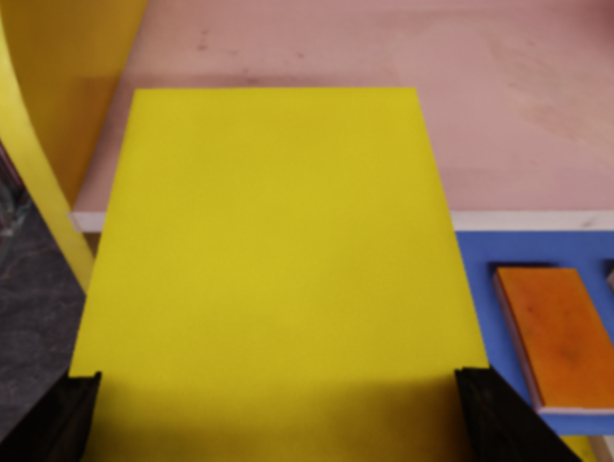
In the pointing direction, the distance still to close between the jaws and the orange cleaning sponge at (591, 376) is 16.6 cm.
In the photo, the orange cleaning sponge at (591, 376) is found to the right of the gripper.
